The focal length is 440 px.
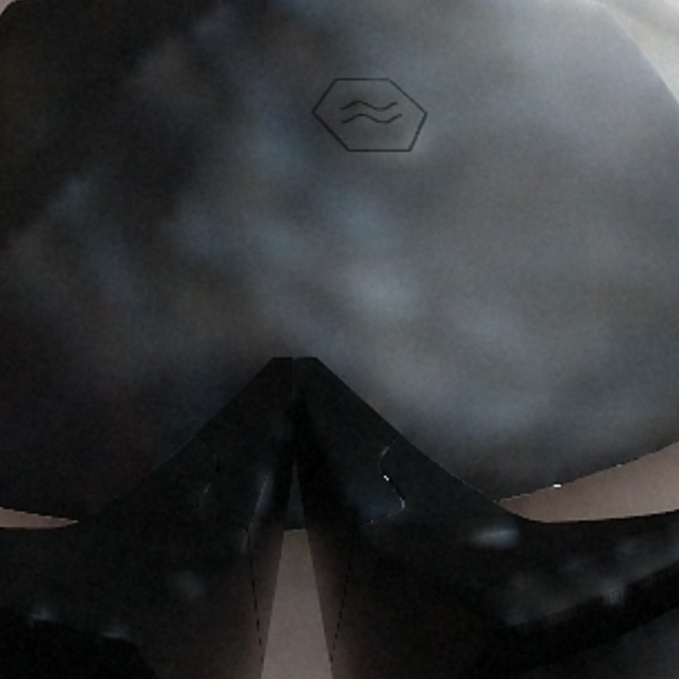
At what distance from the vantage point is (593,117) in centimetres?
15.1

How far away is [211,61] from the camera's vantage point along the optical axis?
13.6cm

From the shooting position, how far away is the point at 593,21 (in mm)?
181

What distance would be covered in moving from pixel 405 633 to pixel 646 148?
0.207 meters

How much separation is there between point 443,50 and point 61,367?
0.180 m

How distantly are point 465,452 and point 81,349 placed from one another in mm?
102

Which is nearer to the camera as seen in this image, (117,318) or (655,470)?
(117,318)

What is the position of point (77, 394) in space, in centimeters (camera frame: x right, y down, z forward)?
(-6.6, 1.6, 10.0)

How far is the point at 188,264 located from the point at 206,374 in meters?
0.031

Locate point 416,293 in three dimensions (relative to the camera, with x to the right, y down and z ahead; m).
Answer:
(0.021, -0.012, 0.118)

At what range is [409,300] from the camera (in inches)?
4.63

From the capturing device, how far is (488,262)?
12.4 centimetres

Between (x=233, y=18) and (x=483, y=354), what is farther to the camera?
(x=233, y=18)

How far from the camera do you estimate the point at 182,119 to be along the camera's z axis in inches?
5.00

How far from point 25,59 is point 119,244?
0.121 meters

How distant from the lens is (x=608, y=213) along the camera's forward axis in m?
0.136

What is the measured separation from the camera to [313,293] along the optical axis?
115 millimetres

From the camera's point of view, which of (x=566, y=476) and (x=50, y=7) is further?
(x=50, y=7)

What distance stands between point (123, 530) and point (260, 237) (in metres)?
0.095

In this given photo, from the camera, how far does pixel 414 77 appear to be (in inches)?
5.66

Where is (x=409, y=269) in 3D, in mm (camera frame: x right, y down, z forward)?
(20, -19, 120)
